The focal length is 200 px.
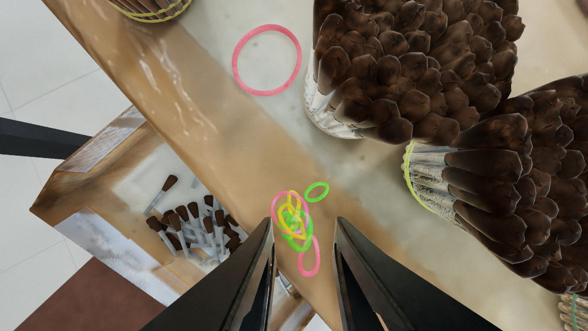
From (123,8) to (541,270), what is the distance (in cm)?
20.4

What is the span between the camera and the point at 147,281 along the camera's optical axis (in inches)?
9.04

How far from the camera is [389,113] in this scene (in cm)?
5.4

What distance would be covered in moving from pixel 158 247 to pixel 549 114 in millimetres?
330

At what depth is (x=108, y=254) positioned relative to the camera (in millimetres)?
222

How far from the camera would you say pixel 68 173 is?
20.6 centimetres

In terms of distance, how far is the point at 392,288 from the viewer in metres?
0.048

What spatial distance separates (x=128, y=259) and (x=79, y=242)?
4.9 centimetres

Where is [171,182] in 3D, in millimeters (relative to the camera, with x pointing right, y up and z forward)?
(-156, -22, 253)

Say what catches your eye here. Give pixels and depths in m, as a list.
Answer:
- rubber bands [296,213]: 0.101 m

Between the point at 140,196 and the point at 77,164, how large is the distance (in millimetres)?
68

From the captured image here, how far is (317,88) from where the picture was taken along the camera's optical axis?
7.7 cm

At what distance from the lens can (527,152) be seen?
54 mm

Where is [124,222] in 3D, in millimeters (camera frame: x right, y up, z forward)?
(-206, -69, 241)

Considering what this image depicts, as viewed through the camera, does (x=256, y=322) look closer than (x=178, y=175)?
Yes

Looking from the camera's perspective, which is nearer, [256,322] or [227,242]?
[256,322]

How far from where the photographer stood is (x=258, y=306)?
76 millimetres

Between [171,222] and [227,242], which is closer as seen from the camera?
[171,222]
